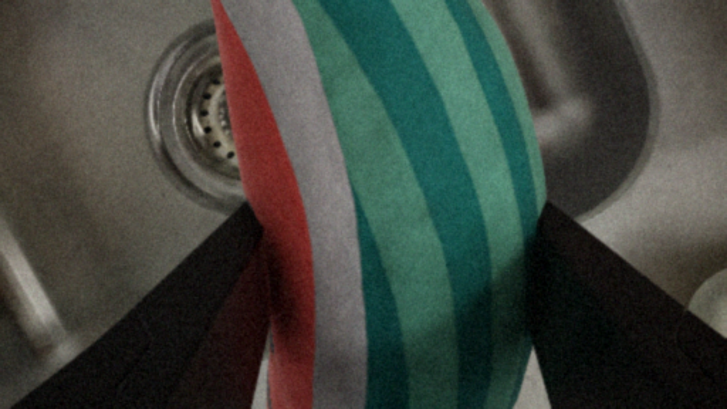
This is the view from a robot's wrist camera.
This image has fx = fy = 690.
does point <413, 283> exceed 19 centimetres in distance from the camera no
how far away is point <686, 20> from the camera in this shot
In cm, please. approx. 25.0 centimetres
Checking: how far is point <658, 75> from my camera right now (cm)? approx. 25.4 centimetres
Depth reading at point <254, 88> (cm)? approx. 9.3 centimetres
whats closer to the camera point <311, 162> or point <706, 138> point <311, 162>
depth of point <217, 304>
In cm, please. approx. 8.5 centimetres
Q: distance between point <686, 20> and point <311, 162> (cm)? approx. 21.1 centimetres
